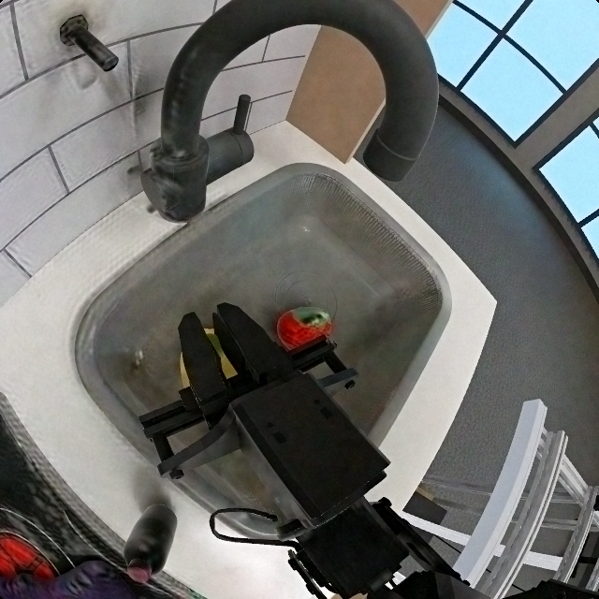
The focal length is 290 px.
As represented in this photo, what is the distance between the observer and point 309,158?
0.23 m

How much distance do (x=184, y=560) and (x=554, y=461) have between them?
32.3 cm

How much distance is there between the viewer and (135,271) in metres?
0.15

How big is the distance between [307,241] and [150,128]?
179 mm

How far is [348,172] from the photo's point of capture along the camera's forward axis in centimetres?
24.0

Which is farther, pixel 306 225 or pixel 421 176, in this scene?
pixel 421 176

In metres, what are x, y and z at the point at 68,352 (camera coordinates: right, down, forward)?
(-0.129, 0.030, 0.125)

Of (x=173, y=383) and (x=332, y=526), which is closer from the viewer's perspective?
(x=332, y=526)

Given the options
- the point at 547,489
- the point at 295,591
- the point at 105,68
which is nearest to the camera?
the point at 105,68

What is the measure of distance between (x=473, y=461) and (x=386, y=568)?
48.63 inches

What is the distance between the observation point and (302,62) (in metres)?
0.18

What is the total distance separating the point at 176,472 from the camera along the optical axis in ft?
0.30

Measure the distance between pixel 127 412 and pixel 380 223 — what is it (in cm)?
22.2

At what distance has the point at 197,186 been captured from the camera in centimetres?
15.2

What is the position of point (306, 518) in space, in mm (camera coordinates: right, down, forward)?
(2, 61, 65)

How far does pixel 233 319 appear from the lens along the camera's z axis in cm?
13.7

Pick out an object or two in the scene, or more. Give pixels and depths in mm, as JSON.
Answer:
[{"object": "tap lever", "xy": [241, 115], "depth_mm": 149}, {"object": "dark bottle", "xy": [161, 519], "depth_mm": 93}]

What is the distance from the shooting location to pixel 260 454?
0.250 feet
